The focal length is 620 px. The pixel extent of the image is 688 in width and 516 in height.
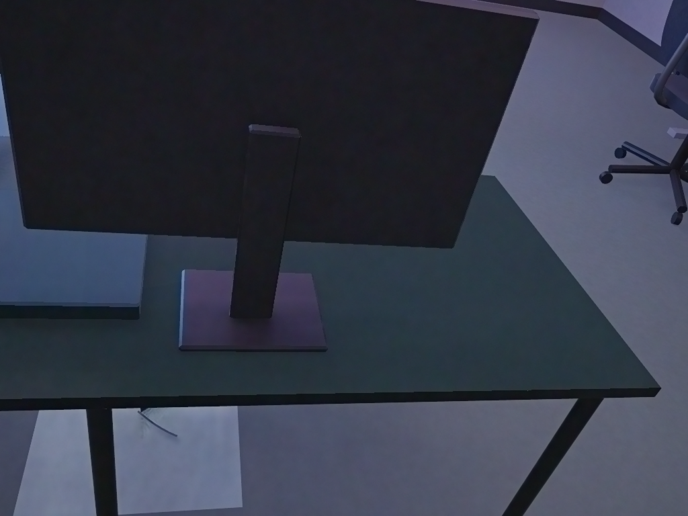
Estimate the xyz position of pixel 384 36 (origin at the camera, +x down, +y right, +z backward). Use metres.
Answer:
(-0.238, 0.044, -0.665)

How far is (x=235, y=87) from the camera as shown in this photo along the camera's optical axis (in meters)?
0.672

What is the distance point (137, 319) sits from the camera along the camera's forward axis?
83.7cm

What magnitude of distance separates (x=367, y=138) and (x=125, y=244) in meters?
0.406

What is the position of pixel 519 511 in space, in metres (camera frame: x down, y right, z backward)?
(0.487, 0.336, -1.188)

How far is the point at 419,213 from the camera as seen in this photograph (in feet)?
2.710

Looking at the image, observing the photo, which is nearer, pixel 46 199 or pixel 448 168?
pixel 46 199

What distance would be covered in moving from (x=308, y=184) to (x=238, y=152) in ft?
0.313

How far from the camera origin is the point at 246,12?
2.049ft

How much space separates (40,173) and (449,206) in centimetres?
50.1

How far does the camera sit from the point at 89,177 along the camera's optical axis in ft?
2.329

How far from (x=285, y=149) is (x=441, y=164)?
0.205 m

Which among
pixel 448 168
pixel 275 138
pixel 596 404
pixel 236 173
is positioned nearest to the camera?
pixel 275 138

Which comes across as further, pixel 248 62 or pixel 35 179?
pixel 35 179

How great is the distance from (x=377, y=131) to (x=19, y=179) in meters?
0.411

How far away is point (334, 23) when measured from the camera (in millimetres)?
647

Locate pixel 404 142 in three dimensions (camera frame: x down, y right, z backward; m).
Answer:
(-0.141, 0.074, -0.752)

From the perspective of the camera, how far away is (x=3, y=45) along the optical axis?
60.5cm

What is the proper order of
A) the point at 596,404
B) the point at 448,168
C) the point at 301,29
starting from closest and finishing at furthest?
the point at 301,29 → the point at 448,168 → the point at 596,404

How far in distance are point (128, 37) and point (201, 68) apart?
7.7 centimetres

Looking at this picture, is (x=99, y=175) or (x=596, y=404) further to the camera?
(x=596, y=404)

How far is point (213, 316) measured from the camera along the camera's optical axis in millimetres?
853

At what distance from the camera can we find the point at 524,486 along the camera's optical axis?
115.7 cm
